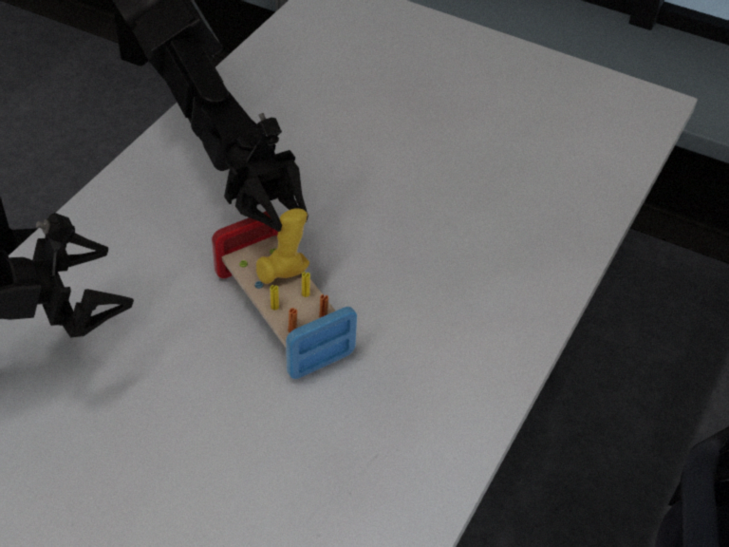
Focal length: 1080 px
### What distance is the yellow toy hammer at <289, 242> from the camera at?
About 152cm from the camera.

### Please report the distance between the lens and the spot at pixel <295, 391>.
It's 150cm away.

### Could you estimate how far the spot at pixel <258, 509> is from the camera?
137cm from the camera.

